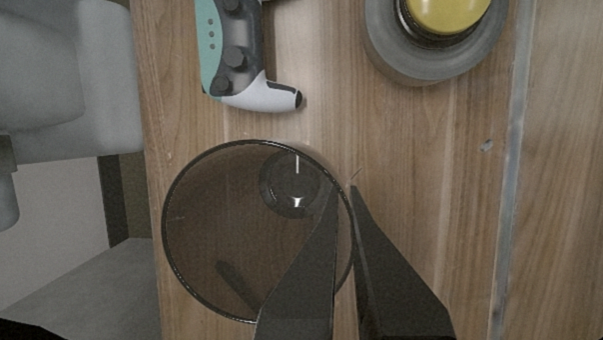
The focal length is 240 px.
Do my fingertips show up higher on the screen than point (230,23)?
no
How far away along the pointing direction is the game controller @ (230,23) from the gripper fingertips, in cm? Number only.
18
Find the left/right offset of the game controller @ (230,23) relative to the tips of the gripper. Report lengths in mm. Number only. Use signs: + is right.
-111
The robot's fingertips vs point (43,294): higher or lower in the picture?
higher
